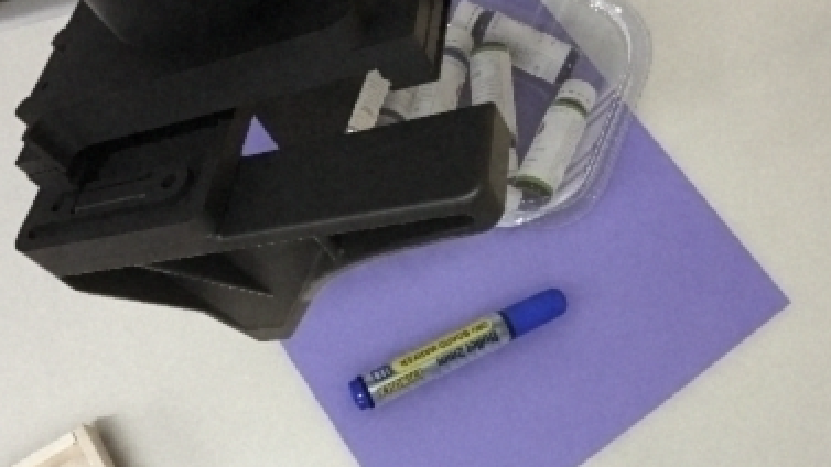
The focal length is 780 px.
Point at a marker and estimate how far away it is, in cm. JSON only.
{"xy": [375, 386], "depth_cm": 40.4}
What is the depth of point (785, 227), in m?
0.469
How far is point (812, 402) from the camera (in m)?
0.439
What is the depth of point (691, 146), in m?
0.481
